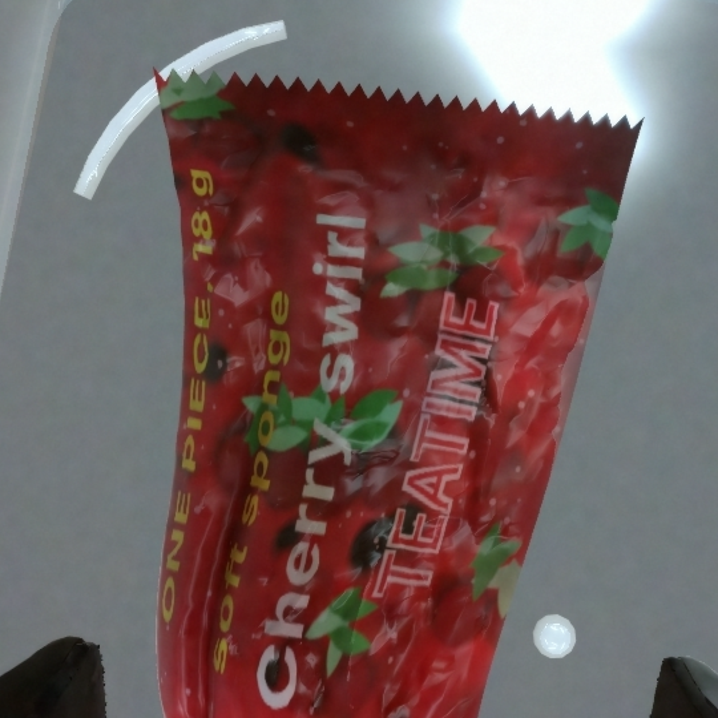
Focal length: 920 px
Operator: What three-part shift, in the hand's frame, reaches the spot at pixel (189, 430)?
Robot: Left 24 millimetres, up 17 millimetres, forward 26 millimetres.
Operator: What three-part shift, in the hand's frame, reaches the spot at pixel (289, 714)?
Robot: Left 10 millimetres, down 9 millimetres, forward 7 millimetres.
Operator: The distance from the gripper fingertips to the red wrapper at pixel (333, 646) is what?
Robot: 11 millimetres.
